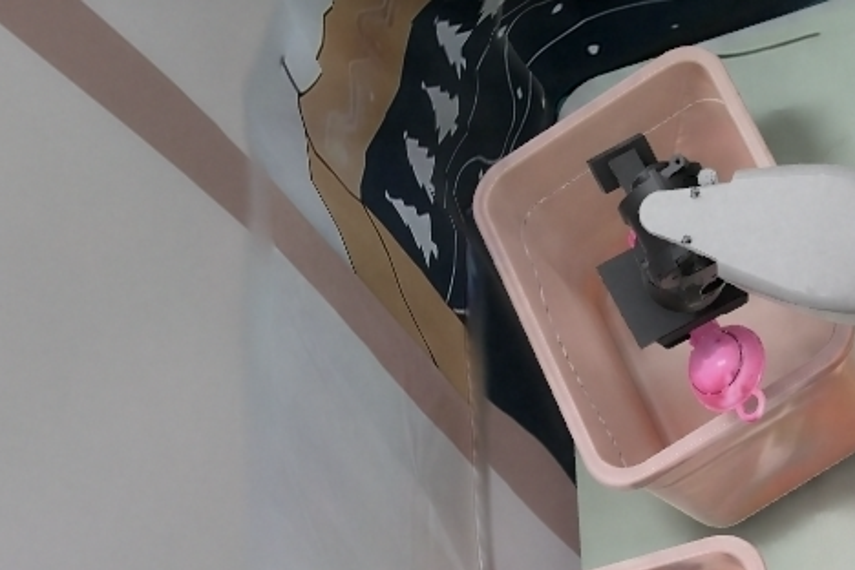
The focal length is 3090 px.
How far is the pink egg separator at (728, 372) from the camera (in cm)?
215.6
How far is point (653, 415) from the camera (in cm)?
243.2
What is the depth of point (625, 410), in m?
2.377
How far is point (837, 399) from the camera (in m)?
2.248
